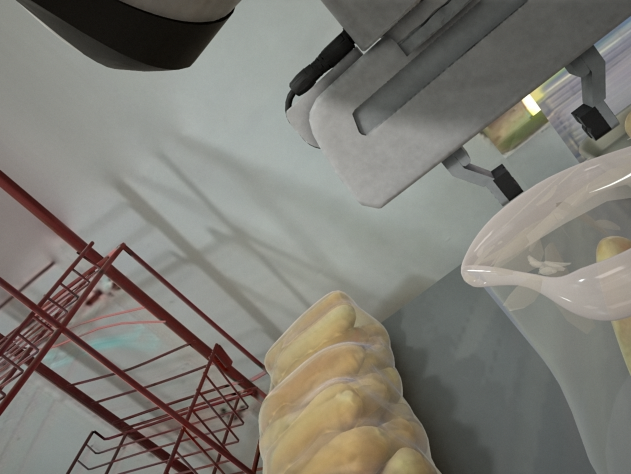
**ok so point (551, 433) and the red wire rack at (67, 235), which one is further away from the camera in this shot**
The red wire rack at (67, 235).

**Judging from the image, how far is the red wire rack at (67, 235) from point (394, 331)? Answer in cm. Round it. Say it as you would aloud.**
Forty-seven centimetres.

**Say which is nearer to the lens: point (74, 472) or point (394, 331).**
Point (394, 331).

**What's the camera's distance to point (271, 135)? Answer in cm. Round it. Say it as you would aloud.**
Eighty centimetres.

